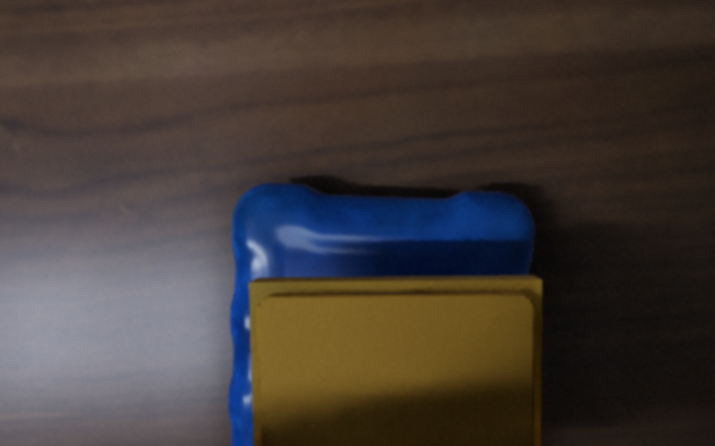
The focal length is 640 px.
[request] Along the viewing direction, how far away is the spot at pixel column 452, row 427?
(a) 13 centimeters
(b) 7 centimeters
(c) 4 centimeters
[reply] (a) 13 centimeters
[request] How far is the spot at pixel column 438, row 439 from where the picture was taken?
(a) 13 centimeters
(b) 7 centimeters
[reply] (a) 13 centimeters
[request] Quick one: depth of the large yellow block near column 426, row 421?
(a) 13 centimeters
(b) 25 centimeters
[reply] (a) 13 centimeters
[request] closer to camera: the spot at pixel column 324, row 245 or the spot at pixel column 57, row 214?
(a) the spot at pixel column 57, row 214
(b) the spot at pixel column 324, row 245
[reply] (b) the spot at pixel column 324, row 245
[request] From this vantage point, how far off is the spot at pixel column 80, row 286?
(a) 21 centimeters
(b) 35 centimeters
[reply] (a) 21 centimeters
[request] Tell me the distance from the camera to the spot at pixel column 116, row 54.
(a) 21 centimeters
(b) 34 centimeters
[reply] (a) 21 centimeters
[request] I'd like the distance from the camera to the spot at pixel column 40, row 355.
(a) 21 centimeters
(b) 10 centimeters
(c) 93 centimeters
(d) 44 centimeters
[reply] (a) 21 centimeters
